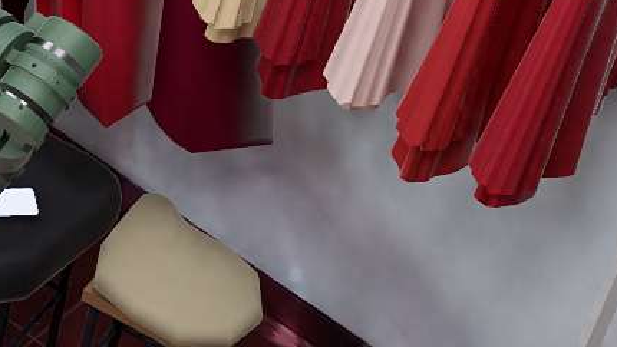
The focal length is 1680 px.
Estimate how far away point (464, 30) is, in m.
2.390
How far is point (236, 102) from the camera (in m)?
3.020
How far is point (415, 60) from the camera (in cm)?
260.8
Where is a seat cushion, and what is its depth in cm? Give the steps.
Location: (207, 284)
Edge pixels: (113, 230), (245, 333)
Size in pixels = sqrt((245 - 113)^2 + (333 - 230)^2) = 167 px
Physical size: about 30.1 cm
Depth = focal length * physical size / size in pixels = 1680 * 30.1 / 167 = 302.8 cm
